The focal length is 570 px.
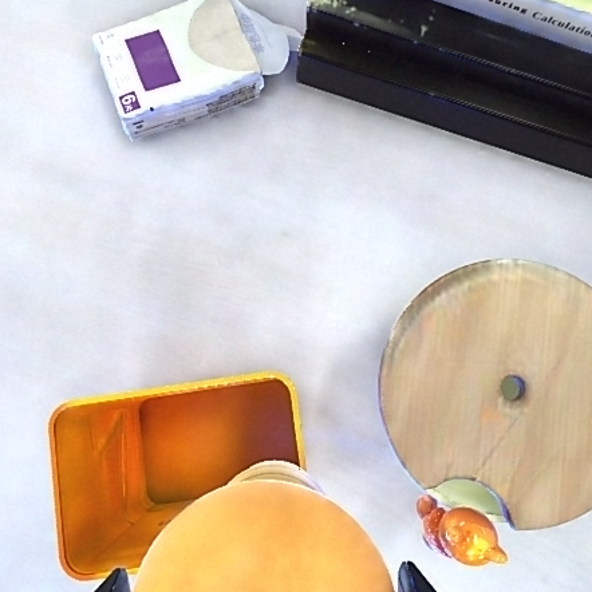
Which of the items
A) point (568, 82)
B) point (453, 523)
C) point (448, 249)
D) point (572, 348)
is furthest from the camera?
point (448, 249)

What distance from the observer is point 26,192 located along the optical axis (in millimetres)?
318

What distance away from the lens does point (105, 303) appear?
0.309 meters

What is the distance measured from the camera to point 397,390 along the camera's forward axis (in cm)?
22.4

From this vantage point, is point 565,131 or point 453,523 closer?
point 453,523

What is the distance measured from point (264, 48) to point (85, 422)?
21.4 cm

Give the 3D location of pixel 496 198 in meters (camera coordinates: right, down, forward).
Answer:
(0.110, -0.053, 0.321)

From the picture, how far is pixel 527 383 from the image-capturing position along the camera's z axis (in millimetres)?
226

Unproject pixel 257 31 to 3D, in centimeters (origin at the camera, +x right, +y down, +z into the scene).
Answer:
(-2.1, -14.2, 31.5)

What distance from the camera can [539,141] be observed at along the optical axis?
1.002 ft

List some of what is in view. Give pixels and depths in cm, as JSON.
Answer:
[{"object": "black book", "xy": [354, 78], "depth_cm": 30.6}, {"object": "wooden lid", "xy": [448, 421], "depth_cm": 22.2}]

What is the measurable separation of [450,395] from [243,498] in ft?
0.497

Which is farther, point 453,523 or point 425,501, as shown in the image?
point 425,501

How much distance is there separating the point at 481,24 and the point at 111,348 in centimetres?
24.8

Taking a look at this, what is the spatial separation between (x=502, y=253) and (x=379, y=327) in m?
0.079

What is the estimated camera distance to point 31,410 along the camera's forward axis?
0.300 m

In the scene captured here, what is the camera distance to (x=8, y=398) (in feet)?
0.988

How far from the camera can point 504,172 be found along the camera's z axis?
0.323 metres
